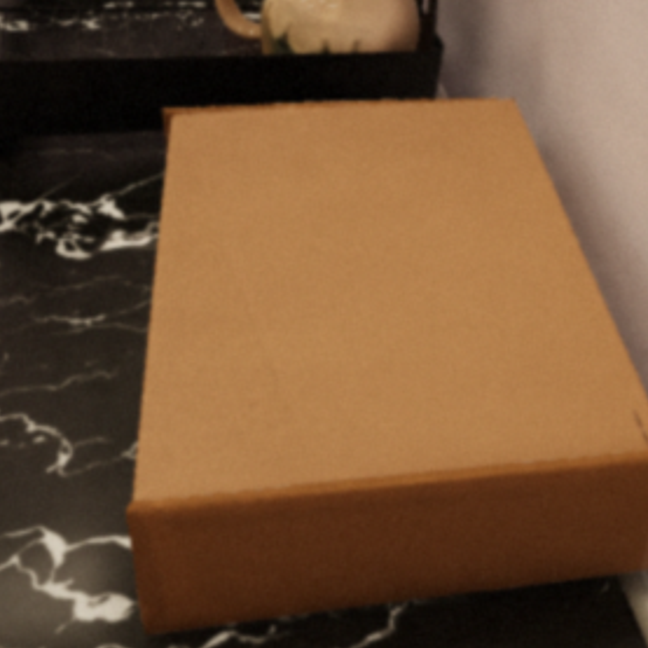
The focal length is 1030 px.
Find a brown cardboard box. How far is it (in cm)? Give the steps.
Pixel: (368, 291)
Opposite edges: (145, 373), (610, 312)
Span in the image = √((610 - 145)² + (373 - 312)²) = 469 px
Physical span ≈ 18.3 cm
Distance = focal length · physical span / span in the image = 1030 · 18.3 / 469 = 40.2 cm
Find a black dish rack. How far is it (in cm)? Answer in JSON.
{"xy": [43, 92], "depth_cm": 57.8}
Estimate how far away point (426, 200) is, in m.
0.478
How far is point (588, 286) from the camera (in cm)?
43.3
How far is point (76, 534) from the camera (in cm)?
38.7
